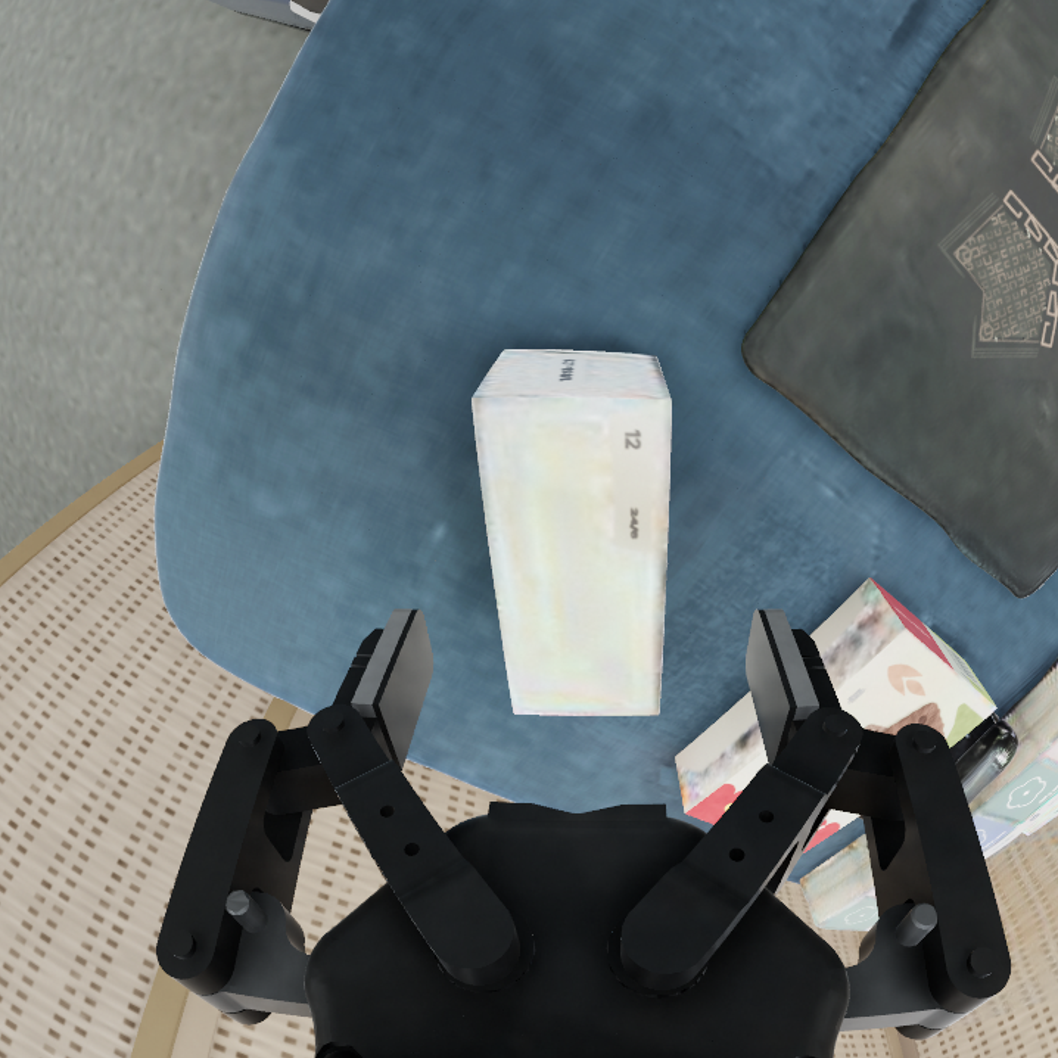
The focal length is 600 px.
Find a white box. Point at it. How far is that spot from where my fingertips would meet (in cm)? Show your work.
Where the fingertips would meet: pixel (587, 623), depth ≈ 15.9 cm
White box: pixel (590, 538), depth ≈ 19.2 cm
Forward = object depth − fingertip depth = 19.2 − 15.9 = 3.3 cm
Right of the fingertips ≈ 0.0 cm
Down from the fingertips ≈ -2.4 cm
Distance = √(forward² + right² + down²) = √(3.3² + 0.0² + (-2.4)²) = 4.1 cm
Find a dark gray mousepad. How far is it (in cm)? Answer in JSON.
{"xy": [954, 279], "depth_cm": 19.4}
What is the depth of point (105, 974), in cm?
31.1
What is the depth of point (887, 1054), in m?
0.665
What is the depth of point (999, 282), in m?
0.193
